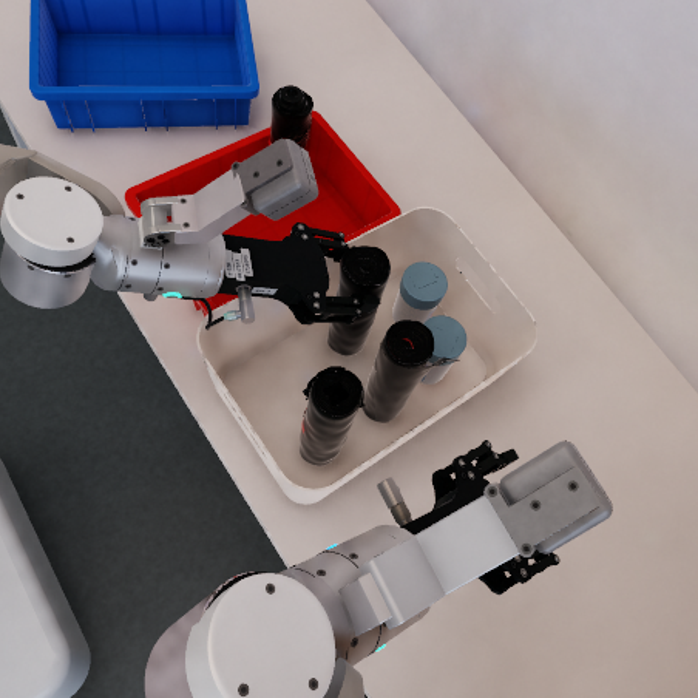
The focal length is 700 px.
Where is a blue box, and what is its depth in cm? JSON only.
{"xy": [198, 48], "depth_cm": 90.7}
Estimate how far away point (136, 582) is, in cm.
128.8
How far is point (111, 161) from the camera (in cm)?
81.2
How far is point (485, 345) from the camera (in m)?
0.79
